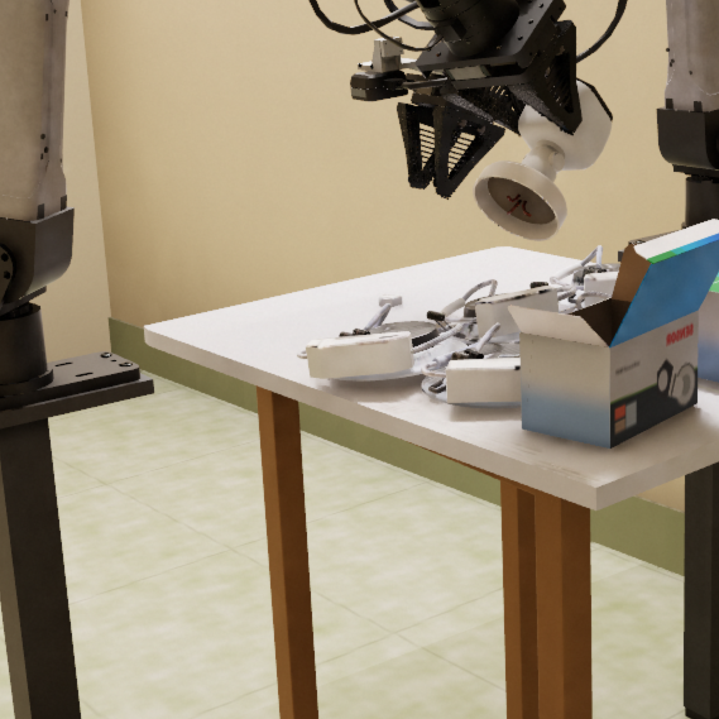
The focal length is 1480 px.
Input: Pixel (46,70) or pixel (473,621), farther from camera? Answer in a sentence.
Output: Pixel (473,621) is the farther one.
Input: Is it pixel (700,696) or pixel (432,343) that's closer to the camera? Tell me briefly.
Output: Looks like pixel (432,343).
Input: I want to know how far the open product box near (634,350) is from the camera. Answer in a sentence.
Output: It's about 1.02 m away.
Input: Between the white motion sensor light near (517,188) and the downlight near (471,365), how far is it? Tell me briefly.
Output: 0.14 m or so.
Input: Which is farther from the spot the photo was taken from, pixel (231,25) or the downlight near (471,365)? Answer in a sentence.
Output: I'd go with pixel (231,25).
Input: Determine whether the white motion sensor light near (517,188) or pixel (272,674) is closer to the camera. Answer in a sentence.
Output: The white motion sensor light near (517,188) is closer to the camera.
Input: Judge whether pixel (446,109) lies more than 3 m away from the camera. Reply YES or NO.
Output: NO
